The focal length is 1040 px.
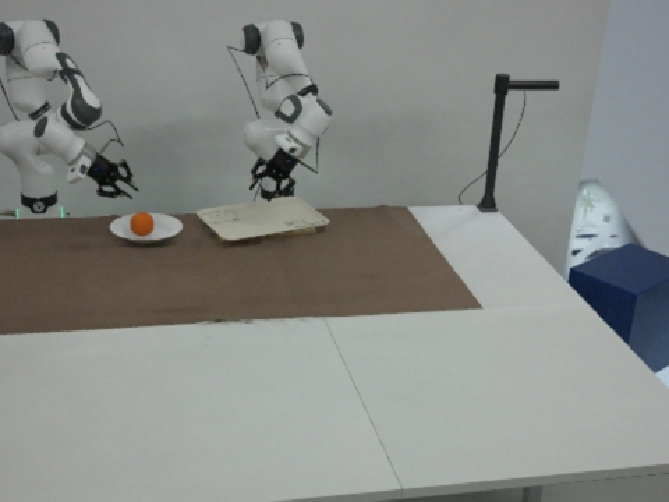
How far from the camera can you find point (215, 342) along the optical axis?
2677 millimetres

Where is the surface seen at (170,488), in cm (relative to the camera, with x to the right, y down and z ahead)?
(-33.1, 48.0, 210.9)

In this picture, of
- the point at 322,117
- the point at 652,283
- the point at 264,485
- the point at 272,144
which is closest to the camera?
the point at 264,485

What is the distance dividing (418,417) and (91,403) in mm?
750

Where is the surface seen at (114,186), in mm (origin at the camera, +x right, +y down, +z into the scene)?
(-667, -197, 3173)

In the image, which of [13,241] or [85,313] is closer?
[85,313]

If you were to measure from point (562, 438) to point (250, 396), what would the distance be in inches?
28.44

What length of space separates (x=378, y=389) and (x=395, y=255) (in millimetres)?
805

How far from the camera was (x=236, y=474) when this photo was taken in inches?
85.12

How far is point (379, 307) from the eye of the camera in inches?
114.23

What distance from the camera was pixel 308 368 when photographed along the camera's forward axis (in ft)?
8.451

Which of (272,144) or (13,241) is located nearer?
(13,241)

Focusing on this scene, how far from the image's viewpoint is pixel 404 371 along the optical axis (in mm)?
2586

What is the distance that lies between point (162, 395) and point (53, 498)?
42.8 cm

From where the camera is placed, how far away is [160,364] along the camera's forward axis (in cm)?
256.0

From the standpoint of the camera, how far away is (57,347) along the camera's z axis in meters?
2.612

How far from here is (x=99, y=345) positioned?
2.635m

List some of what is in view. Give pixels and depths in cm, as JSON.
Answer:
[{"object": "white plate", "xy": [163, 226], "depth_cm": 333.2}, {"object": "cream rectangular tray", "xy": [262, 218], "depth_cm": 340.9}]
